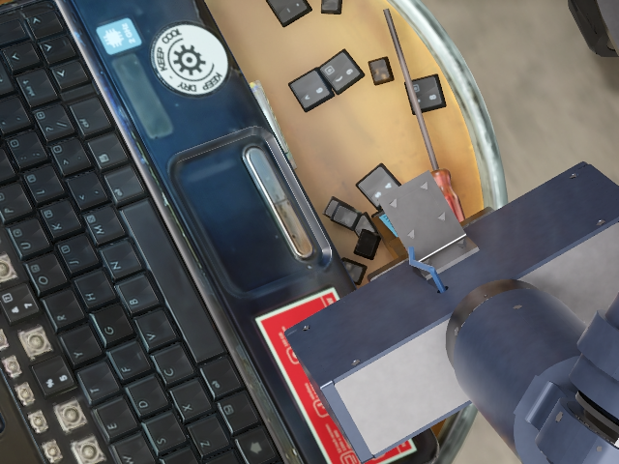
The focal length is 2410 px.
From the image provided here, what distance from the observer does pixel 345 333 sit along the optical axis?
1.061 metres

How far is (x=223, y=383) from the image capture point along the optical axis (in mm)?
1132

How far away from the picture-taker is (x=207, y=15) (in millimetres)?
1204

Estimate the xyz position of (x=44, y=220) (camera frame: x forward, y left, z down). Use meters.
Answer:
(1.133, 0.125, -0.005)

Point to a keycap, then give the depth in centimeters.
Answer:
(335,69), 122.4 centimeters

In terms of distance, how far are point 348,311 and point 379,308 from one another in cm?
1.8

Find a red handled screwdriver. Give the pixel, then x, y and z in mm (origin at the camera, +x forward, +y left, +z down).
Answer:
[454,199], at (1196, -72, -16)

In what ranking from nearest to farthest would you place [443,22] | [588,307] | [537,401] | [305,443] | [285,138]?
[537,401] → [588,307] → [305,443] → [285,138] → [443,22]

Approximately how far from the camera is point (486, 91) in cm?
180.2

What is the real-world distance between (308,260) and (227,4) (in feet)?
0.497

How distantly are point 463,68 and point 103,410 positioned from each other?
26.3cm

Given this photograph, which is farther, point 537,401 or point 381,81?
point 381,81

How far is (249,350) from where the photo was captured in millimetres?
1144

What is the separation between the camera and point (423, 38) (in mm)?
1224

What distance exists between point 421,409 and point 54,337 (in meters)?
0.185

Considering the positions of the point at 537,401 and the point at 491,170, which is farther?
the point at 491,170

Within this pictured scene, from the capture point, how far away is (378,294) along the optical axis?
3.546 feet

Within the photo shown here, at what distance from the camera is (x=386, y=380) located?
3.388 ft

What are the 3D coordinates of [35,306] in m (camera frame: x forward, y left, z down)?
(1.114, 0.127, 0.035)
